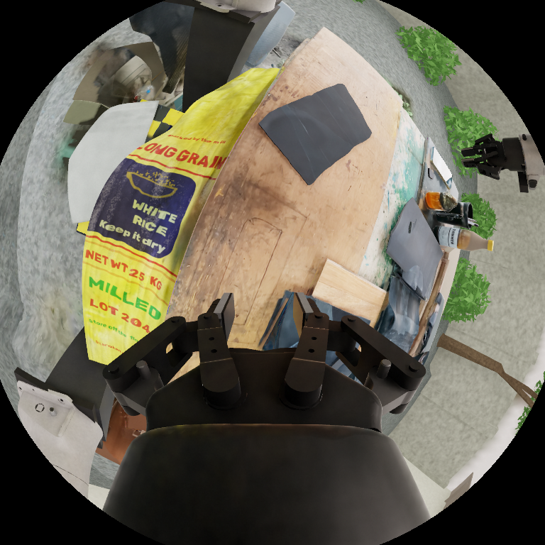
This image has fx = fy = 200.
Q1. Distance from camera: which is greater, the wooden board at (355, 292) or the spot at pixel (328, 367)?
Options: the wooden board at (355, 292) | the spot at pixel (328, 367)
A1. the wooden board at (355, 292)

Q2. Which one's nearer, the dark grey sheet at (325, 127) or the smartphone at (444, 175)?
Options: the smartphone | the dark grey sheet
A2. the dark grey sheet

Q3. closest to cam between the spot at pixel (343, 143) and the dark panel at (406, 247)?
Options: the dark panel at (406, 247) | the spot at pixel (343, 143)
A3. the spot at pixel (343, 143)

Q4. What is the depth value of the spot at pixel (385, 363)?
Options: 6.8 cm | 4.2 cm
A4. 6.8 cm

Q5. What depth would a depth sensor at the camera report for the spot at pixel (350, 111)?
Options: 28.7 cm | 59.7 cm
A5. 28.7 cm

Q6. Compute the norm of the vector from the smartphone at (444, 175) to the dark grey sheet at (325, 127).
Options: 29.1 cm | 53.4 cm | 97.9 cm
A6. 53.4 cm

